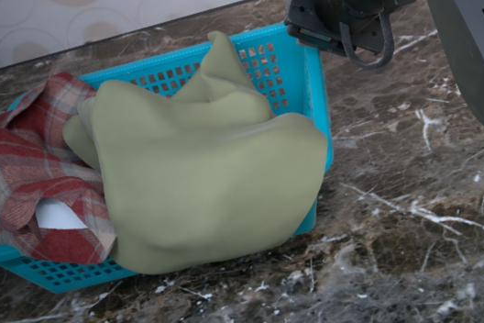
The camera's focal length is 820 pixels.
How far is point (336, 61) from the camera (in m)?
1.060
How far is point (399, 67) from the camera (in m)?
1.024
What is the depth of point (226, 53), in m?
0.834
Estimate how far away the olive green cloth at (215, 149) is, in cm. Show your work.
True size ≈ 19.0 cm
Edge pixels: (104, 194), (303, 115)
Size in pixels = sqrt((303 - 104)^2 + (194 - 115)^2) = 214 px
Distance from the camera = focal length * true size / size in pixels = 820 * 19.0 / 214 = 72.8 cm
